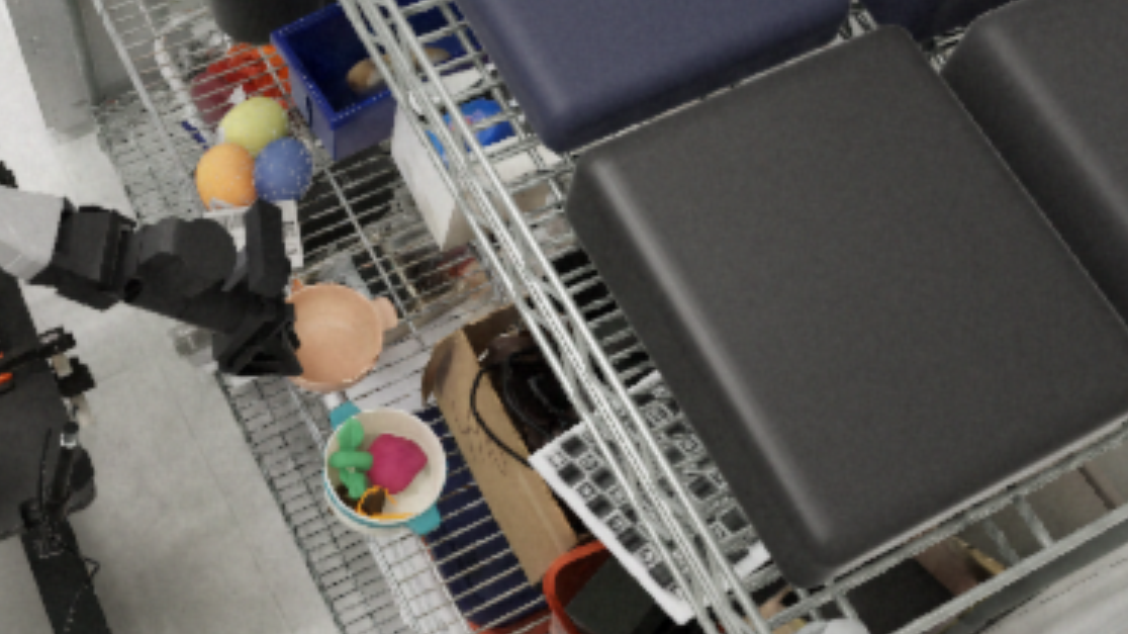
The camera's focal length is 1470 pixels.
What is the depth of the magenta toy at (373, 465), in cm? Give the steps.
True size ≈ 8.3 cm
Edges: (337, 452), (411, 480)
Size in the image = sqrt((411 - 337)^2 + (480 - 452)^2) = 79 px
Depth = focal length * true size / size in the image = 1470 * 8.3 / 79 = 154.4 cm
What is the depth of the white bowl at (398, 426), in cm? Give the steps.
True size ≈ 13.3 cm
Edges: (378, 536), (388, 409)
Size in the image = sqrt((388 - 378)^2 + (536 - 409)^2) = 127 px
Depth = focal length * true size / size in the image = 1470 * 13.3 / 127 = 153.9 cm
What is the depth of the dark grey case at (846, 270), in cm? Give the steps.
True size ≈ 21.8 cm
Edges: (734, 85), (984, 496)
Size in the image = sqrt((984 - 734)^2 + (496 - 85)^2) = 481 px
Depth = focal length * true size / size in the image = 1470 * 21.8 / 481 = 66.6 cm
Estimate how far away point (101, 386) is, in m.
2.343
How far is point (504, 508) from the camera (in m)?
1.489
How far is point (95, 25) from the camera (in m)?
2.257
